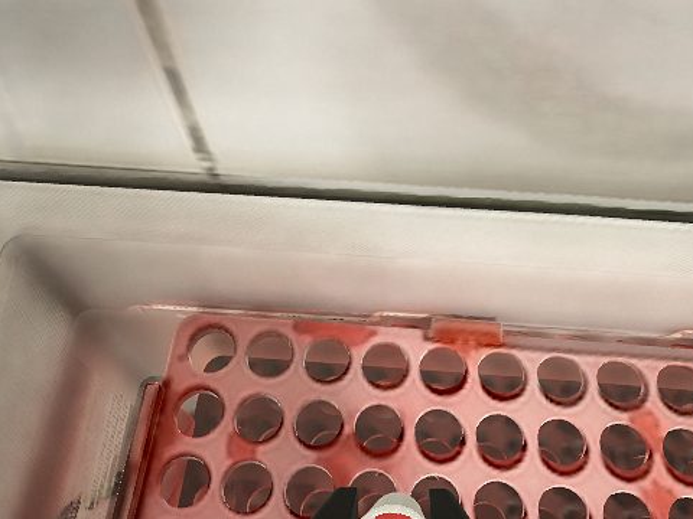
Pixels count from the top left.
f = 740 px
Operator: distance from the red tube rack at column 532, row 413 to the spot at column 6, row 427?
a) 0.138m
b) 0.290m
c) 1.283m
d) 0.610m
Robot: a) 0.138m
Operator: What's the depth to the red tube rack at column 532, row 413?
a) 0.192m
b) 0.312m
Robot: a) 0.192m
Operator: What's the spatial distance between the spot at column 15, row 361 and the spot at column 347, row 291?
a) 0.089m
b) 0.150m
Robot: a) 0.089m
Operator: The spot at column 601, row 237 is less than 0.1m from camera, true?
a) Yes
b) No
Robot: b) No
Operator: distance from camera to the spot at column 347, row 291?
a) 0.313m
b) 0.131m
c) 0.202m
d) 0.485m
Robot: c) 0.202m
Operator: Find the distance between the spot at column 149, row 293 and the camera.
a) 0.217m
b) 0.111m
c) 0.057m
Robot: a) 0.217m
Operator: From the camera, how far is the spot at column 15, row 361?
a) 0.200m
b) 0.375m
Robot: a) 0.200m
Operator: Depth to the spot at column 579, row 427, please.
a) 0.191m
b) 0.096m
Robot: a) 0.191m
